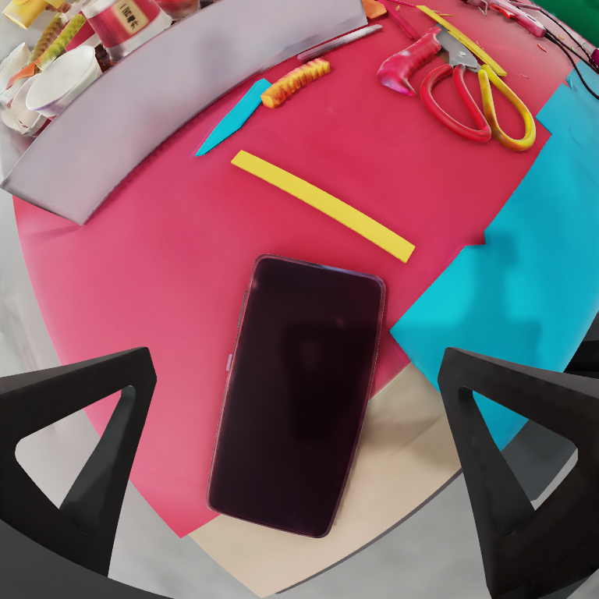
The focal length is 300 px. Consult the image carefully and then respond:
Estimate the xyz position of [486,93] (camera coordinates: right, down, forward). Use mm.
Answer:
(166, -184, 182)

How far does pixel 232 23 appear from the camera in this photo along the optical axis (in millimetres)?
158

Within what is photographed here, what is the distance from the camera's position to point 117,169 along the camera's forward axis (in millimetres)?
194

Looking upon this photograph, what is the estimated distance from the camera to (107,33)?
0.152m

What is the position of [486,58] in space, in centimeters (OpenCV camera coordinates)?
(18.9, -24.4, 18.7)

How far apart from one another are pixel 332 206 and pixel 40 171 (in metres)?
0.210

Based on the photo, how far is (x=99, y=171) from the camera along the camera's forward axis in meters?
0.181

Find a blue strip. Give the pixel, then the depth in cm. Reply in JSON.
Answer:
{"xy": [252, 97], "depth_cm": 20.6}

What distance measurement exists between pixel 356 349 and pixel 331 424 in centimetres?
4.4

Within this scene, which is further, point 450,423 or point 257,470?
point 257,470

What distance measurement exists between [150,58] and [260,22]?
98 millimetres

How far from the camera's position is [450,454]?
0.151 metres

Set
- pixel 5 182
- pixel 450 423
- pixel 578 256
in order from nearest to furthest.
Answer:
1. pixel 450 423
2. pixel 5 182
3. pixel 578 256

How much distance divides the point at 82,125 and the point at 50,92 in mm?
117

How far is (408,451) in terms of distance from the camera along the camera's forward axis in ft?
0.508

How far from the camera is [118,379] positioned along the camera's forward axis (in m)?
0.070

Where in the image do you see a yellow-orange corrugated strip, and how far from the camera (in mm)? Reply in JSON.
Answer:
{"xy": [299, 76], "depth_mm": 195}

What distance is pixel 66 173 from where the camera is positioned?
0.521 ft

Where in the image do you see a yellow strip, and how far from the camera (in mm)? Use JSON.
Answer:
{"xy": [365, 228], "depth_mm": 177}

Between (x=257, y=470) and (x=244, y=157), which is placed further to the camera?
(x=244, y=157)

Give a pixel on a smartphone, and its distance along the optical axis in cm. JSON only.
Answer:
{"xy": [320, 310], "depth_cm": 16.5}
